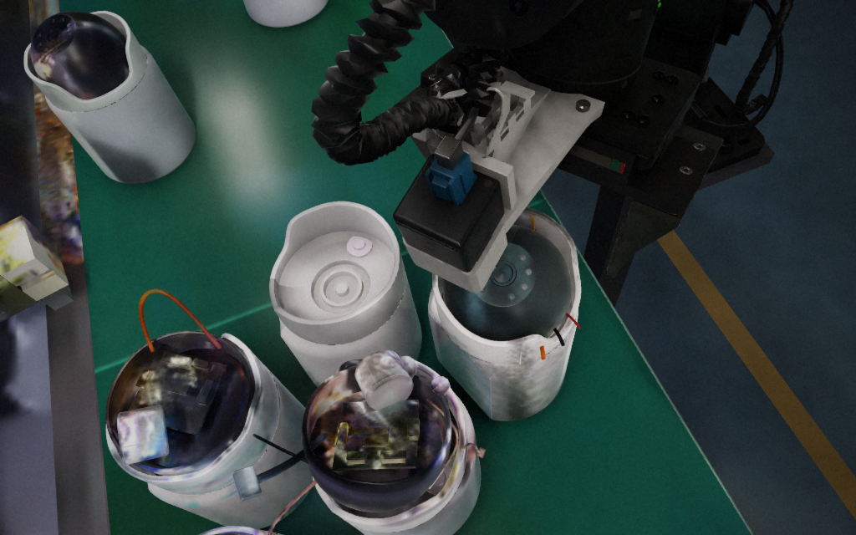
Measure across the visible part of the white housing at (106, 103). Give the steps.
Physical size ≈ 9.0 cm
Edges: (68, 129), (159, 67)
Apparent size = √((159 - 68)² + (129 - 67)²) = 110 px
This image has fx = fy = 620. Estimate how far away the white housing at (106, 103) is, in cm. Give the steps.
Depth = focal length × physical size / apparent size = 620 × 9.0 / 110 = 50.7 cm
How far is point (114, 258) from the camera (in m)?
0.53
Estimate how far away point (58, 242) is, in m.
0.54
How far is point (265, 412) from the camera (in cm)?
32.8
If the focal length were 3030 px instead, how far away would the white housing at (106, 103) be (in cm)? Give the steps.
Depth = focal length × physical size / apparent size = 3030 × 9.0 / 110 = 247.9 cm
